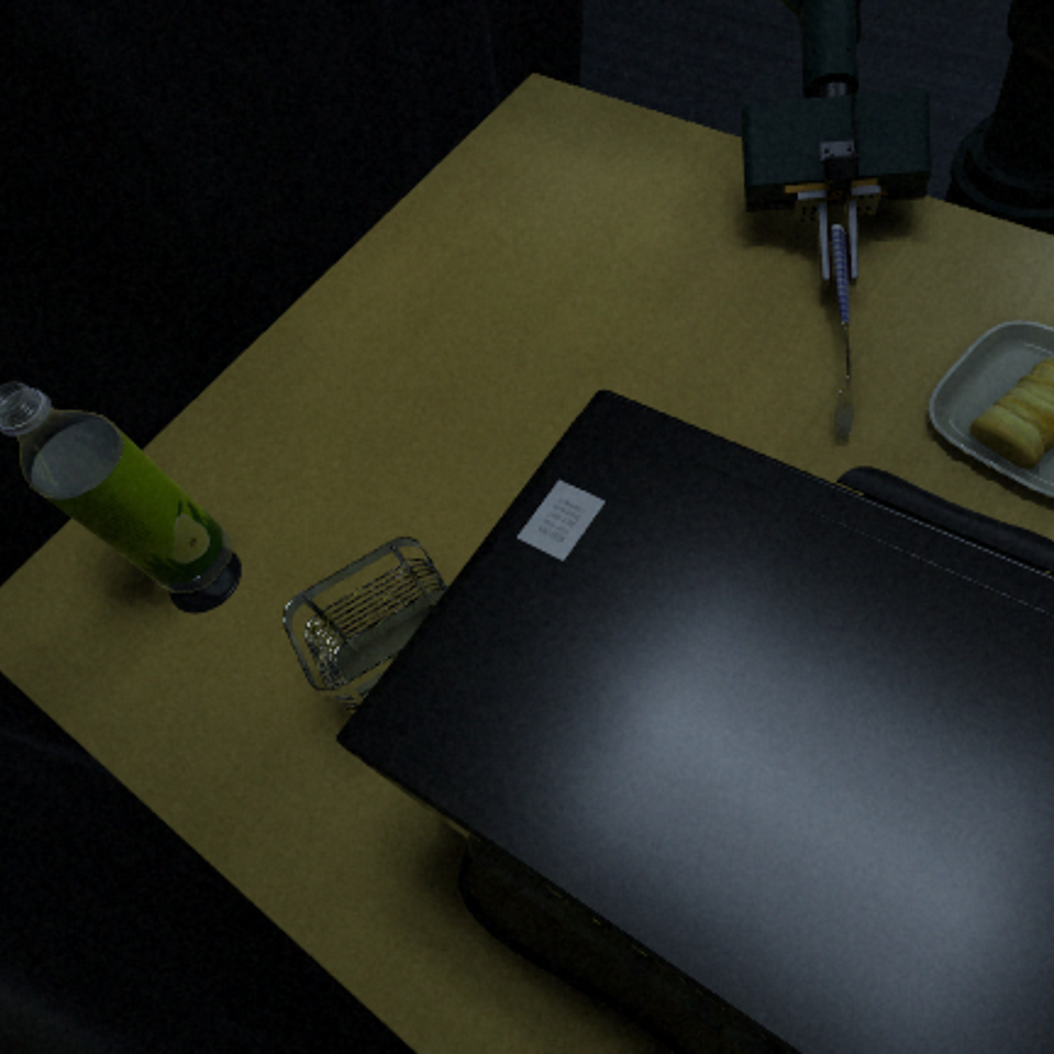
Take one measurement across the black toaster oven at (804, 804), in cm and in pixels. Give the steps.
Actual span ≈ 26.7 cm
Edges: (686, 1010), (973, 512)
Span in the image = √((973 − 686)² + (1010 − 512)²) = 575 px
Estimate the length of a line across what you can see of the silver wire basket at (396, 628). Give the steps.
Actual span ≈ 10.9 cm
Edges: (305, 677), (413, 539)
Span in the image = √((413 − 305)² + (677 − 539)²) = 175 px
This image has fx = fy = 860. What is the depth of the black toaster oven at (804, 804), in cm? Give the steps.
Distance = focal length × actual span / span in the image = 860 × 26.7 / 575 = 39.9 cm
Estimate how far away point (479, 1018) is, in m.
0.52
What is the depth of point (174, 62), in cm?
110.9
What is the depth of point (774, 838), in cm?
35.4
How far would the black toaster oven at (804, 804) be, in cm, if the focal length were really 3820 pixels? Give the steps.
Distance = focal length × actual span / span in the image = 3820 × 26.7 / 575 = 177.4 cm
